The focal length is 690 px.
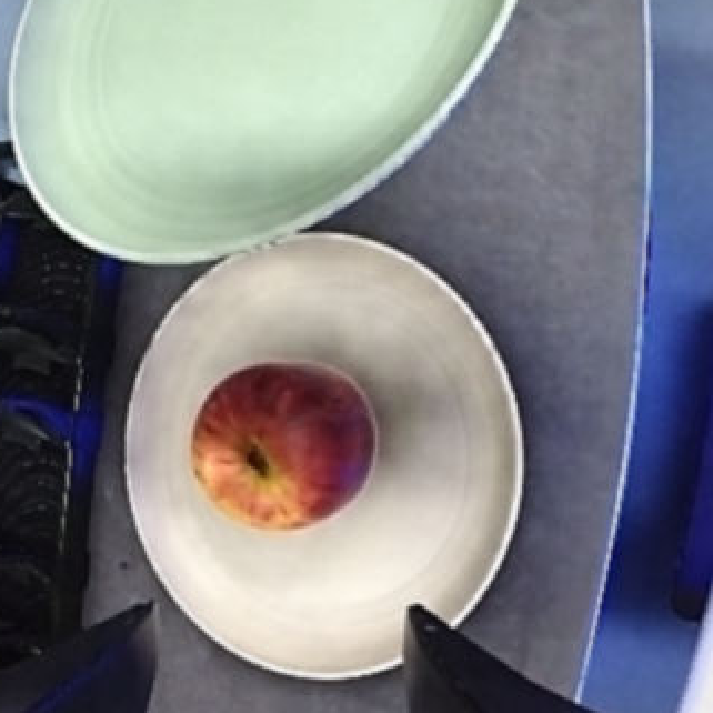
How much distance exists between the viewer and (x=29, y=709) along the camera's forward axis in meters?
0.07

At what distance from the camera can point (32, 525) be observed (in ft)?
1.28

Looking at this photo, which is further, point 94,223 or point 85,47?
point 85,47

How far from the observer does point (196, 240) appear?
0.20 m

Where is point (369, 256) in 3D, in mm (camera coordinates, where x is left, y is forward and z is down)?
(-6, 296, -43)

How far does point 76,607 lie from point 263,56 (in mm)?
326

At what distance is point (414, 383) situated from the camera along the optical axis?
0.30 metres

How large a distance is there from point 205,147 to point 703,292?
898mm

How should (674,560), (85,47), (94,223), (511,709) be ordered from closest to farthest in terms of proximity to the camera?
1. (511,709)
2. (94,223)
3. (85,47)
4. (674,560)

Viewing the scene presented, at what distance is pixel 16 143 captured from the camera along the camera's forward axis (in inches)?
8.63

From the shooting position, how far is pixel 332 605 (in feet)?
1.00

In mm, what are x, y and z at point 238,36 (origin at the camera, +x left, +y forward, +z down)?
(39, 212, -107)

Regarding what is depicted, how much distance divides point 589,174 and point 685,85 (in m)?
0.86

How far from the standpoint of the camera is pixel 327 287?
318 millimetres

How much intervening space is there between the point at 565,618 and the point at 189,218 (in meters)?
0.21

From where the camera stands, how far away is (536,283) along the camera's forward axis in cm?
28.4

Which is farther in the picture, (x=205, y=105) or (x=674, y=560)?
(x=674, y=560)

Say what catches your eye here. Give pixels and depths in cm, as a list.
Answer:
- green plate (189, 98): 21.7 cm
- black plate rack (34, 476): 39.0 cm
